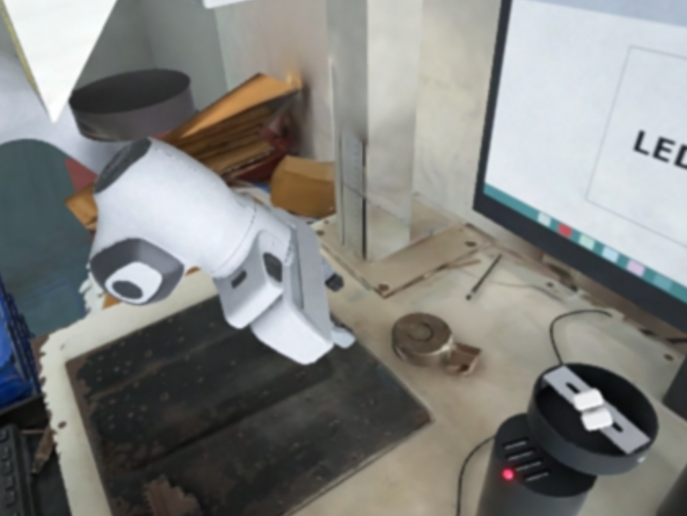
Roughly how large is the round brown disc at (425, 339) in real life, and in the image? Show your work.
True size ~ 6.8 cm
Opposite edges: (391, 339), (452, 339)
Apparent size = 452 - 391 = 61 px
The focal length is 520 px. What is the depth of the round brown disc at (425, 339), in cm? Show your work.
Distance = focal length * true size / apparent size = 520 * 6.8 / 61 = 58.0 cm
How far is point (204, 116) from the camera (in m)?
1.869
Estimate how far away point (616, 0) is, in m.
0.403
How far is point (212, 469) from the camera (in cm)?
51.1
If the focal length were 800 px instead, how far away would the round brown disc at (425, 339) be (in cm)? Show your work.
Distance = focal length * true size / apparent size = 800 * 6.8 / 61 = 89.2 cm
